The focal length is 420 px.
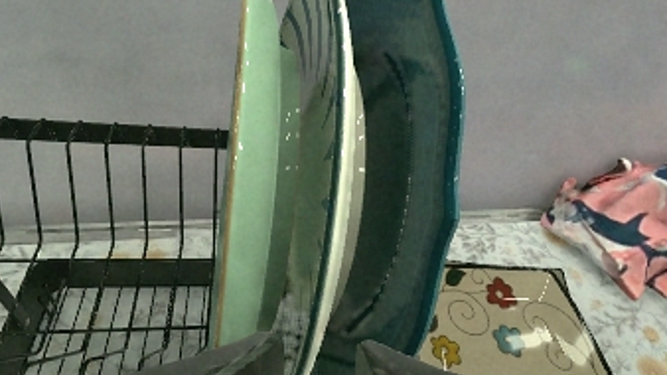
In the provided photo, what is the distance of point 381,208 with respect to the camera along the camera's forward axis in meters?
0.177

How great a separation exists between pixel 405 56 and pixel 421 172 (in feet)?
0.164

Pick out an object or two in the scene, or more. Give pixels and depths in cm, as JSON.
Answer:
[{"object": "green plate", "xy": [255, 210], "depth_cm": 11.5}]

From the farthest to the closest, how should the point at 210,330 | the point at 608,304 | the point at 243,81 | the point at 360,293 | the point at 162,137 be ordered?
the point at 608,304
the point at 162,137
the point at 210,330
the point at 360,293
the point at 243,81

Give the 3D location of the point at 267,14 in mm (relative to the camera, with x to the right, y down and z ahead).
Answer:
(-22, -56, 135)

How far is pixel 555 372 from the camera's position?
1.485 feet

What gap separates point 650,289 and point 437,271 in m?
0.648

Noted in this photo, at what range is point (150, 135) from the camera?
0.965ft

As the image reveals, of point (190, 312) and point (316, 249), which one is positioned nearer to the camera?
point (316, 249)

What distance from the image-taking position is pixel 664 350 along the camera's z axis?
538mm

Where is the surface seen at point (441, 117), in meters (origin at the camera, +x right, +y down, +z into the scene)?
(0.030, -0.021, 0.123)

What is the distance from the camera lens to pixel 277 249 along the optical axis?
144 millimetres

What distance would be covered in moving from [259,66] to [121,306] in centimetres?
42.5

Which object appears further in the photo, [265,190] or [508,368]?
[508,368]

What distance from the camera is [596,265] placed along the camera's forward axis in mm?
616

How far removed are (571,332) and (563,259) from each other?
15.5cm

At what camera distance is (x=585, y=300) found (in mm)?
569

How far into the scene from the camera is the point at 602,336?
0.535 metres
